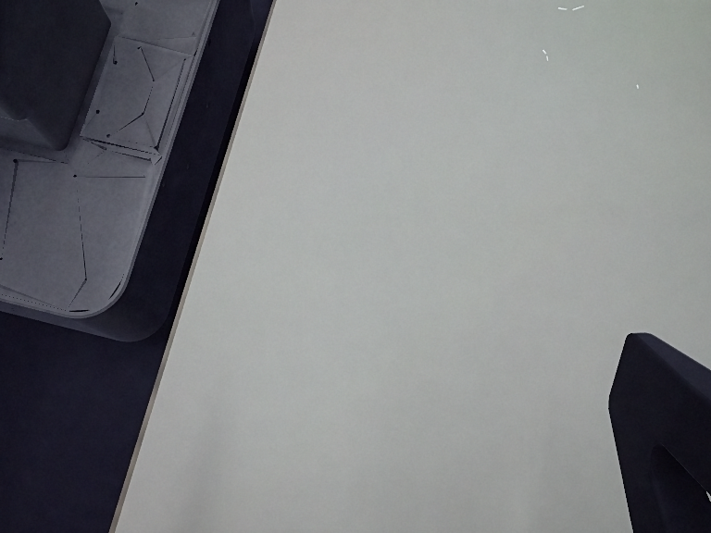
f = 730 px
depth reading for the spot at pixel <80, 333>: 38.6 in.
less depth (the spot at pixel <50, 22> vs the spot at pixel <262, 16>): The spot at pixel <50, 22>.
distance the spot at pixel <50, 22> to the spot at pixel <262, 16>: 18.2 in.
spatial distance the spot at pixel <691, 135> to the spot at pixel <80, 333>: 35.2 in.
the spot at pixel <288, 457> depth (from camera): 8.4 in.
